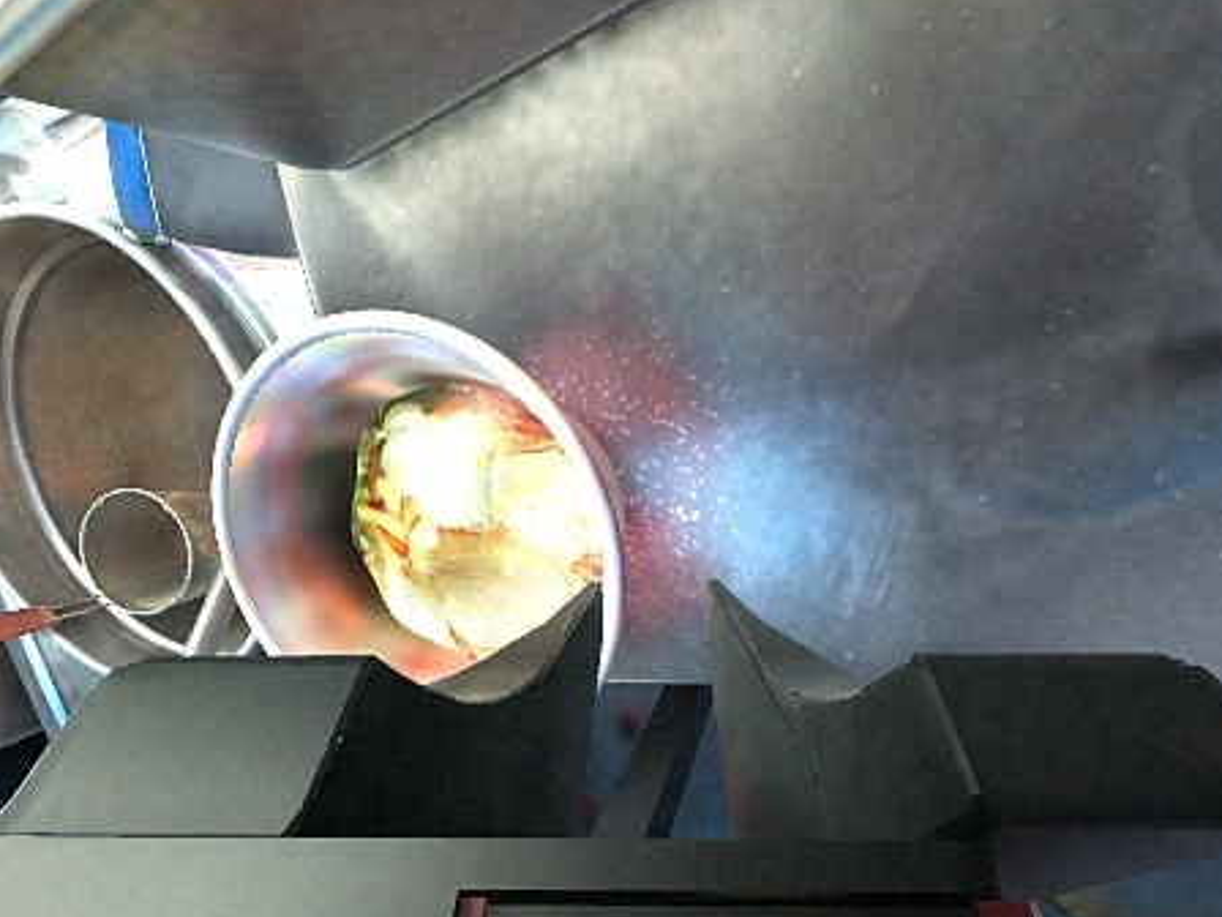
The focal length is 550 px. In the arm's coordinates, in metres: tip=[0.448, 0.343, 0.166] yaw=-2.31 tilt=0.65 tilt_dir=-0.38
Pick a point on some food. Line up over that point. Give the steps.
Food: pixel (443, 476)
Spot straight below the gripper: (718, 497)
Gap right in the picture ≈ -0.093 m
Gap up in the picture ≈ 0.017 m
Picture right, in the arm's axes = (cos(yaw), sin(yaw)) = (cos(-2.31), sin(-2.31)) = (-0.674, -0.739)
Picture up, in the arm's axes = (-sin(yaw), cos(yaw)) = (0.739, -0.674)
Move = gap right × picture right + gap up × picture up = -0.093 × (-0.674, -0.739) + 0.017 × (0.739, -0.674) = (0.075, 0.057) m
Goal = tip + move = (0.448, 0.343) + (0.075, 0.057) = (0.523, 0.400) m
Distance to move = √(0.075² + 0.057²) = 0.094 m
Lined up before moving (within 0.02 m)? 0.094 ≥ 0.02, so no
